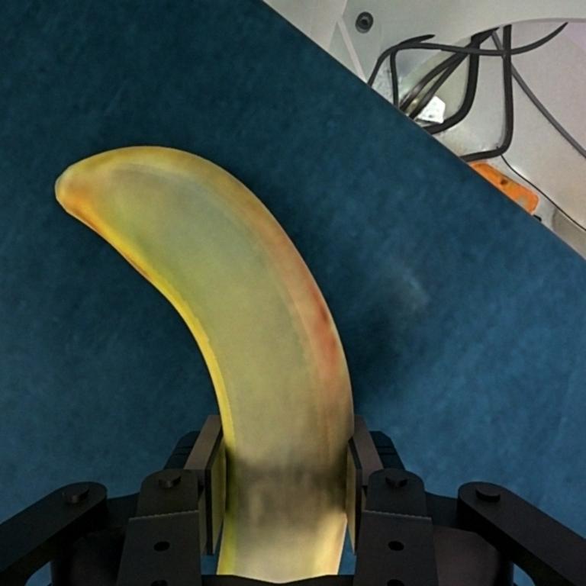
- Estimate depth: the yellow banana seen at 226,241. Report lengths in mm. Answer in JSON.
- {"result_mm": 117}
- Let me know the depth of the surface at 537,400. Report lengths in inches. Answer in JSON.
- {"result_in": 6.8}
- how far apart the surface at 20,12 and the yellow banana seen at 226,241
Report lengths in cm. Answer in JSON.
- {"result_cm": 10.2}
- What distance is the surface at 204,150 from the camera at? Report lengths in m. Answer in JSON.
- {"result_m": 0.157}
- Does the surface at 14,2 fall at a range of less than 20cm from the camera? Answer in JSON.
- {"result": true}
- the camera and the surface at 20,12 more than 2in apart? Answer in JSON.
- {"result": true}
